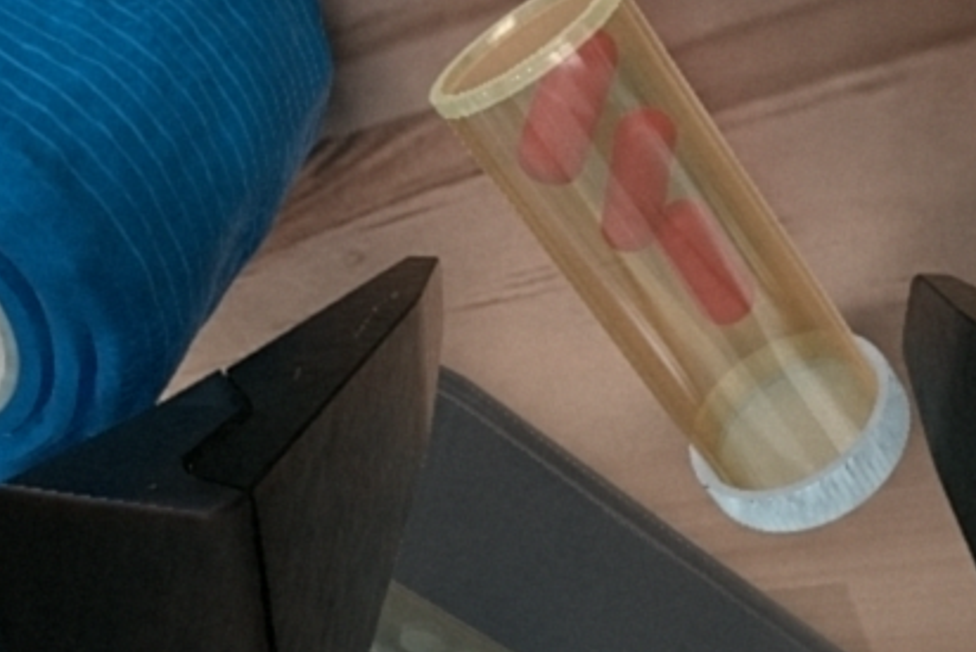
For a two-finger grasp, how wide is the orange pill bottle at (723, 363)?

About 22 mm.

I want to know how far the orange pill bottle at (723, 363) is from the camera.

About 102 mm.

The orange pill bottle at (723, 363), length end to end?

About 60 mm.

